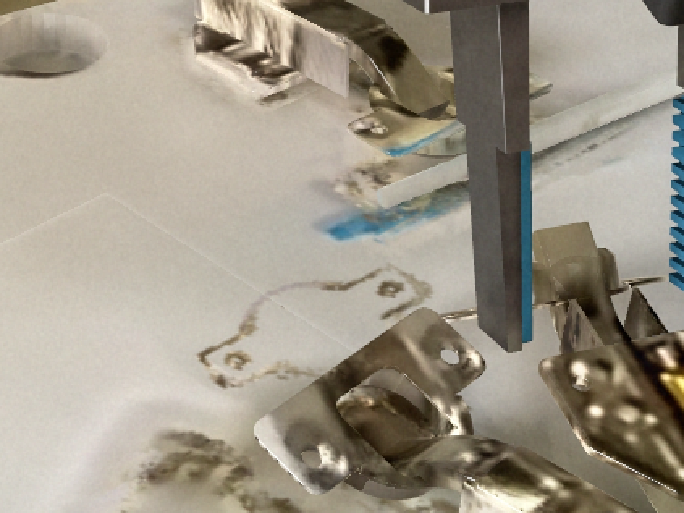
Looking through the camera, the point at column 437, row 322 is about 47.9 cm away.
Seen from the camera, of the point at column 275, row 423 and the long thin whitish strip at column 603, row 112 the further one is the long thin whitish strip at column 603, row 112.
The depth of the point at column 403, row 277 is 53.0 cm.
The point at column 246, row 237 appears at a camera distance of 54.0 cm.
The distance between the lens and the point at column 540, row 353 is 50.8 cm.
